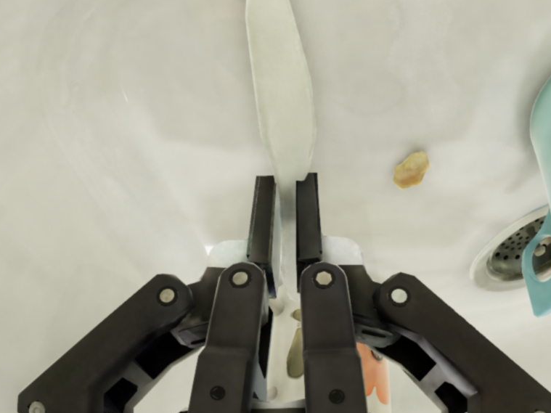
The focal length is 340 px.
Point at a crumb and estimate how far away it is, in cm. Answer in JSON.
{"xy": [417, 163], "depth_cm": 13.8}
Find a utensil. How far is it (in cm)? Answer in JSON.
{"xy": [284, 58], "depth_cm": 8.3}
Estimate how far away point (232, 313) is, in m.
0.071
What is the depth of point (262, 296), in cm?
7.6
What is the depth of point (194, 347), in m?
0.081
